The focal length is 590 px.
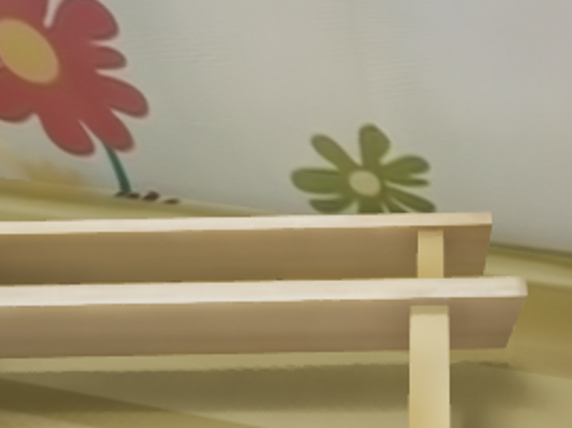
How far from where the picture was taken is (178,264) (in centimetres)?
25.6

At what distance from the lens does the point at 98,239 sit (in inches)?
9.33

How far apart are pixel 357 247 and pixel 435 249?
0.034m

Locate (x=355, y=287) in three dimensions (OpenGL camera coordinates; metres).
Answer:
(0.018, -0.017, -0.141)

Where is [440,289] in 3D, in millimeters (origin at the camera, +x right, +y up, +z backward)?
(37, -18, -136)

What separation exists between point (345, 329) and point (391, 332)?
1.3 cm

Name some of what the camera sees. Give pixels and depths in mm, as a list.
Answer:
- wooden tiered shelf (115,325): 173 mm

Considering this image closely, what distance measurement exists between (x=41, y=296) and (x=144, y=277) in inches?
4.47

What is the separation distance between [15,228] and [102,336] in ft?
0.250

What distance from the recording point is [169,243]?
23.6 centimetres

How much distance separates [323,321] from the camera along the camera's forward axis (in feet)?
0.521

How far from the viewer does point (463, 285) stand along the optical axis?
0.135 meters

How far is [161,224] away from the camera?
0.227 m

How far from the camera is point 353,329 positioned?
165 millimetres

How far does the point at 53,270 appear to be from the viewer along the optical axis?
0.273 meters
